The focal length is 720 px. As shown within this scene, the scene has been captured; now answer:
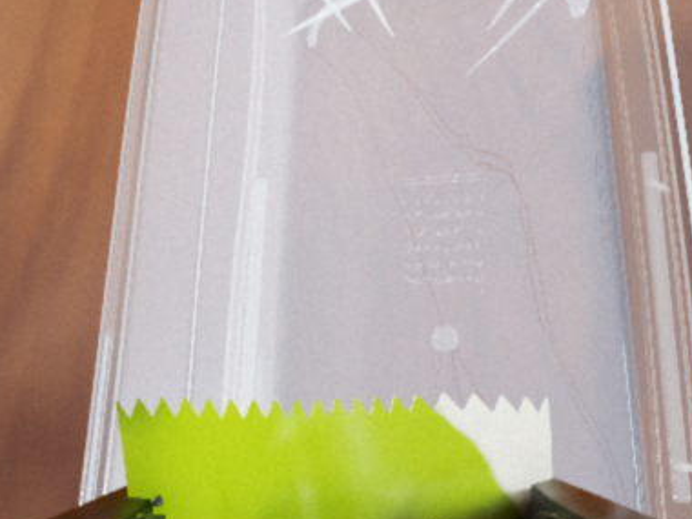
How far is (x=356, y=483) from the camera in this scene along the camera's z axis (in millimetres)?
63

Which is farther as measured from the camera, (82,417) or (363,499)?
(82,417)

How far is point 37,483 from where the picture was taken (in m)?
0.257

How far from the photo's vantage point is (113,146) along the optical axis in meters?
0.293

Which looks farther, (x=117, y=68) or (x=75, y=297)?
(x=117, y=68)

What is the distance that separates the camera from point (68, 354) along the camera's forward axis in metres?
0.270

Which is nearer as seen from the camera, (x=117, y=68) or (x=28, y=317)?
(x=28, y=317)

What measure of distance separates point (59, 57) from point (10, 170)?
56 millimetres

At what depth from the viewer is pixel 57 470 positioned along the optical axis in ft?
0.843

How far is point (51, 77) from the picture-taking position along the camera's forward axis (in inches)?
12.24

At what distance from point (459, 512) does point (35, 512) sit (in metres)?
0.236

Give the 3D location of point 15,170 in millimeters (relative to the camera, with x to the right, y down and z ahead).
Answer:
(-142, -38, 300)

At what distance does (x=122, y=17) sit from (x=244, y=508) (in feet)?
0.973

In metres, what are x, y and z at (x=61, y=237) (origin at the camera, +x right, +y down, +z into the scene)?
(-0.116, -0.009, 0.286)

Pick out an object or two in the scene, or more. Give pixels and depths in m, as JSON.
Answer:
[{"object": "clear plastic bin", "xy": [580, 303], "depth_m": 0.231}]

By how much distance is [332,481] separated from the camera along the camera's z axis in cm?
6.3

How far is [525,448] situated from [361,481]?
1.7cm

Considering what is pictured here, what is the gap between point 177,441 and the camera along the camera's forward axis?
2.51 inches
